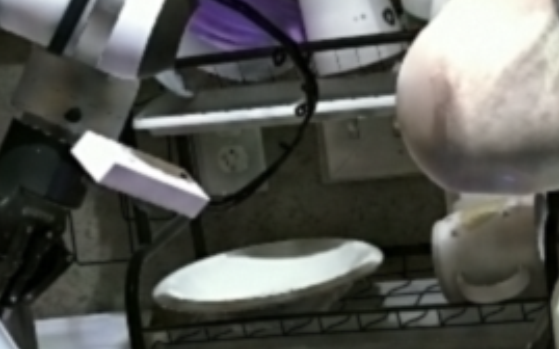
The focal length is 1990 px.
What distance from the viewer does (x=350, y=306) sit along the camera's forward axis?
2.06m

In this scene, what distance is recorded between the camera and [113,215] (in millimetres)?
2193

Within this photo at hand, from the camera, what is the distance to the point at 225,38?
73.26 inches

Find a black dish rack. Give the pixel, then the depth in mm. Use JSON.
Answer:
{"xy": [131, 291], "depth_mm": 1894}

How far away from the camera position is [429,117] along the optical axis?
109.4cm

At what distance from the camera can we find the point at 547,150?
3.575ft

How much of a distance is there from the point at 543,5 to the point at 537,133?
69 mm

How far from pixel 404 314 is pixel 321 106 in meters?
0.28

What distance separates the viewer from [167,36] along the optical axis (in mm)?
1394

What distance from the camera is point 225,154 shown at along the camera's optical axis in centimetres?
213.5

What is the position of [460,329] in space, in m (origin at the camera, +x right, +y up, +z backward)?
(0.173, -0.149, -1.916)

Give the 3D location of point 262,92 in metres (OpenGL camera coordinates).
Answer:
(-0.017, 0.083, -2.009)

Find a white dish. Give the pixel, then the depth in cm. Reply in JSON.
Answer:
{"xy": [221, 296], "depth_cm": 201.2}

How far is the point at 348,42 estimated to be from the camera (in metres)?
1.77
